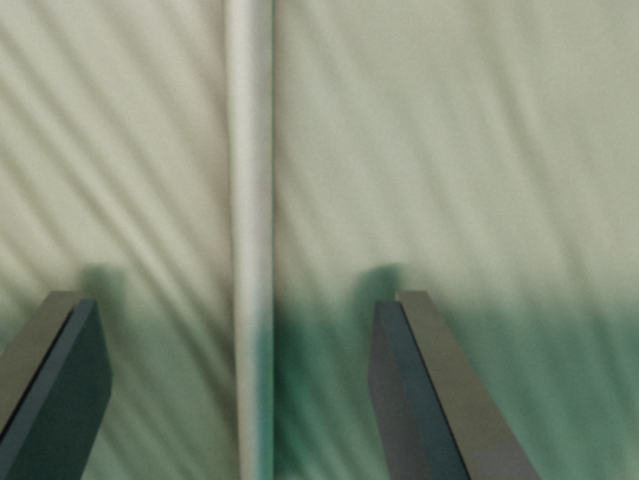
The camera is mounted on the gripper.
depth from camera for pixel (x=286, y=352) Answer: The distance between the lens and pixel (x=286, y=352) is 3.8 in.
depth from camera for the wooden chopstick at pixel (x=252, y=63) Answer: The distance between the lens and the wooden chopstick at pixel (x=252, y=63) is 2.7 in.
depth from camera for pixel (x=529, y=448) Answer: The distance between the lens and pixel (x=529, y=448) is 4.4 in.
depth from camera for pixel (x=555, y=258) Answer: The distance between the lens and pixel (x=555, y=258) is 3.6 in.
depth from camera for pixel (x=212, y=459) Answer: The distance between the lens and pixel (x=212, y=459) is 4.2 in.
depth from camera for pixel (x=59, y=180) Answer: The distance between the lens and pixel (x=59, y=180) is 3.1 in.
